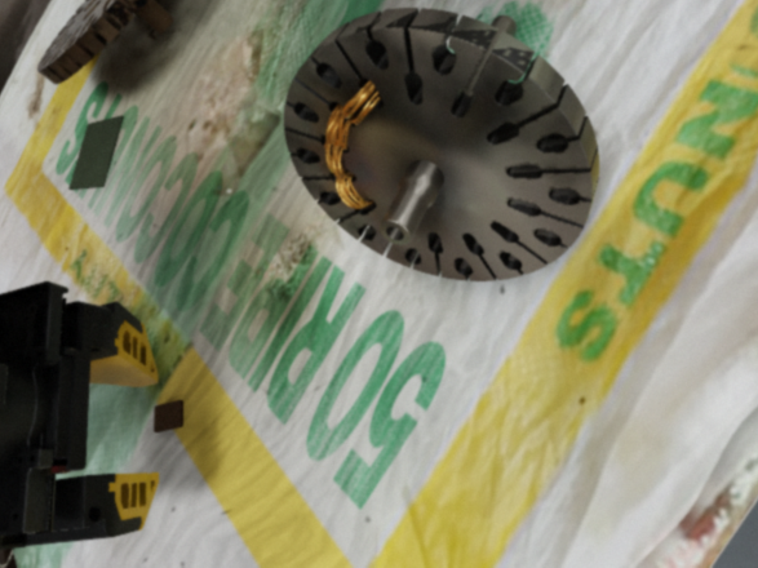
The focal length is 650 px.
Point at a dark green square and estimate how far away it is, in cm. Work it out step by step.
Location: (100, 143)
Edges: (86, 188), (106, 118)
Size in pixels = √((106 − 86)² + (188 − 118)²) = 73 px
Actual size ≈ 5.7 cm
Distance = focal length × actual size ÷ size in pixels = 650 × 5.7 ÷ 73 = 50.8 cm
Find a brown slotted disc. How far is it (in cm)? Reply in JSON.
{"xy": [100, 22], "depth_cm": 40.1}
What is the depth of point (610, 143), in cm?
27.8
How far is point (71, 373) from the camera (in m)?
0.267
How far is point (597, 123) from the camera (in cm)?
28.4
